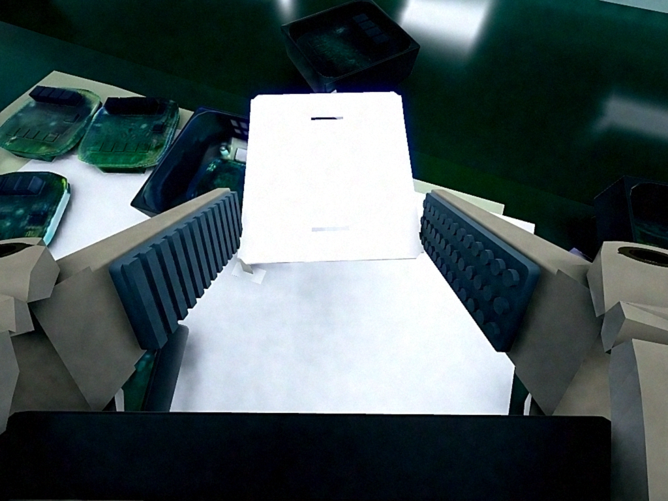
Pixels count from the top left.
camera to the green board at <44, 136> distance pls
242mm
Distance of the surface at <299, 98> from the lens?
116mm
What's the z-distance of the white insert at <374, 193> from the camera?
102mm
What is the depth value of the surface at <441, 351>?
178mm
Estimate, in the real 3D scene, the distance from the surface at <218, 122> to the green board at <44, 136>.
180mm
The surface at <211, 182> closer than 90mm to the lens? Yes or no?
no
Could you estimate how far the surface at <12, 175> is from the camera?
228mm
The surface at <445, 310> — depth?
188mm
